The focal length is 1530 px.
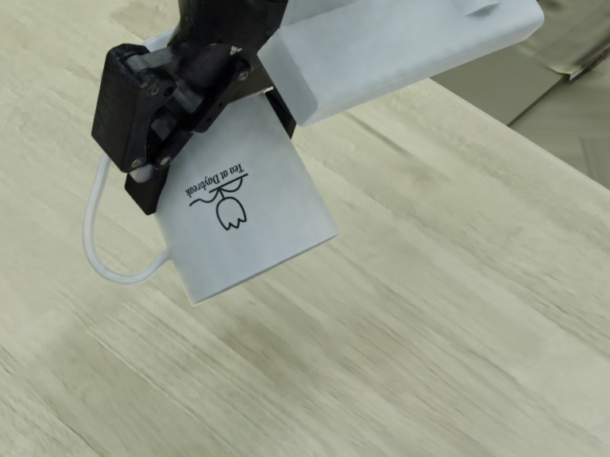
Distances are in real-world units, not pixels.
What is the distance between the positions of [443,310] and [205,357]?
0.471ft

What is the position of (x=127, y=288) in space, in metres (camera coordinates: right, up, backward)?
(-0.103, -0.035, -0.885)

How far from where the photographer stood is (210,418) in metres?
0.821

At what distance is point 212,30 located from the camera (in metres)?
0.676

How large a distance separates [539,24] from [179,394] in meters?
0.297

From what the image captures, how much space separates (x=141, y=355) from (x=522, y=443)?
21.4cm

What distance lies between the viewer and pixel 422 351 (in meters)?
0.866

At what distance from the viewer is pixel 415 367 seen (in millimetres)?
857

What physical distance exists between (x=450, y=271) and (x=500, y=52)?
1320 millimetres

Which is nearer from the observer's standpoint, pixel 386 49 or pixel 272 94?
pixel 386 49

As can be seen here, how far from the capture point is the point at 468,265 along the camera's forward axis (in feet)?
3.012

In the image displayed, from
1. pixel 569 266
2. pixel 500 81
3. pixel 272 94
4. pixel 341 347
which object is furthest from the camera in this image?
pixel 500 81

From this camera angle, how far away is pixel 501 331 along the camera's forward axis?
2.892 feet

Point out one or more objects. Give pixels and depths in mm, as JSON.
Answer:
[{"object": "white mug", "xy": [250, 192], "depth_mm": 737}]

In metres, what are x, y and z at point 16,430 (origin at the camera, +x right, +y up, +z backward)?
(-0.152, -0.107, -0.806)

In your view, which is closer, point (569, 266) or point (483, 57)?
point (569, 266)

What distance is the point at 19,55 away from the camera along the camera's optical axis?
1.031 metres

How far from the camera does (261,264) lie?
73.4 cm
